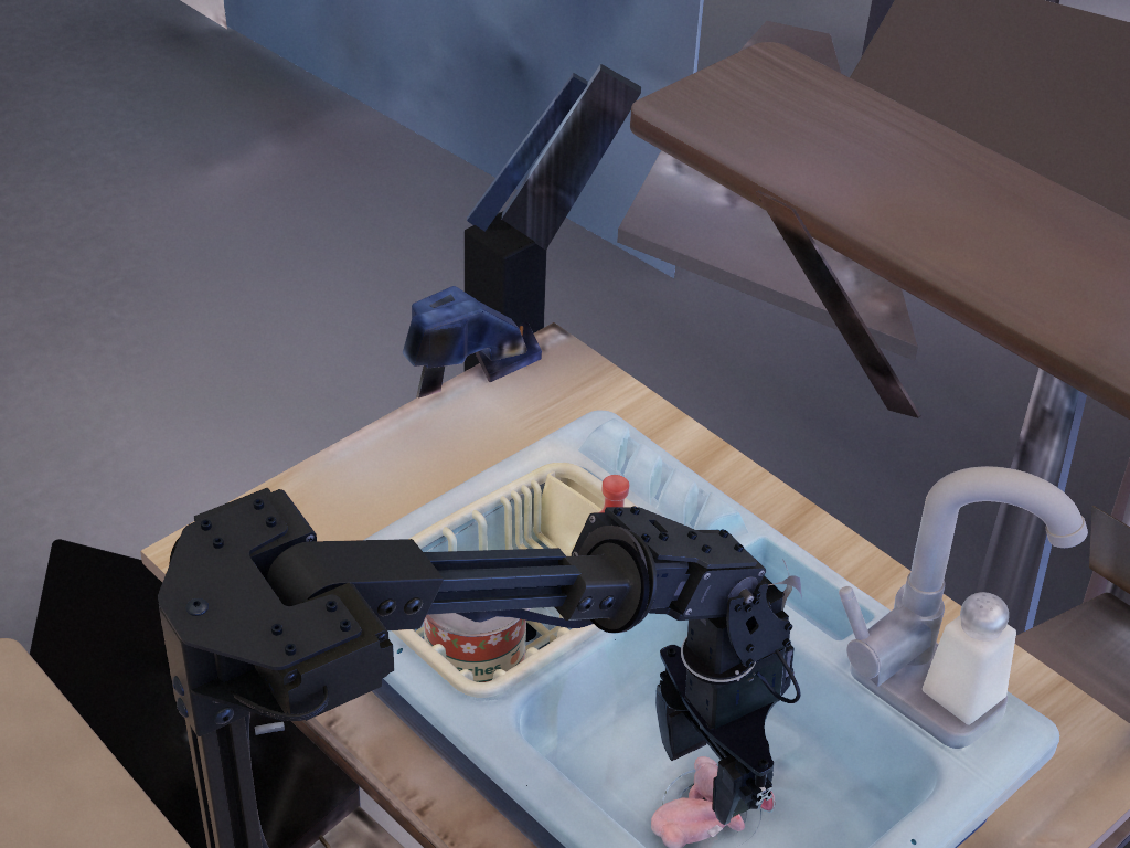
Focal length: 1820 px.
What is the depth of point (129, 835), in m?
1.121
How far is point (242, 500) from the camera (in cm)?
77.7
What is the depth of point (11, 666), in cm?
122.0
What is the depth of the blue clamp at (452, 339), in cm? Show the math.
Actual span ≈ 8.9 cm
Edges: (404, 354), (514, 321)
Apparent span = √((514 - 404)² + (354 - 321)²) = 115 px
Distance = focal length · actual span / apparent span = 1820 · 8.9 / 115 = 140.9 cm
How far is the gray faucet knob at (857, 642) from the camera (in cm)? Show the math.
Actual span ≈ 5.5 cm
Edges: (839, 590), (869, 677)
Apparent span = √((869 - 839)² + (677 - 590)²) = 92 px
Distance = focal length · actual span / apparent span = 1820 · 5.5 / 92 = 108.8 cm
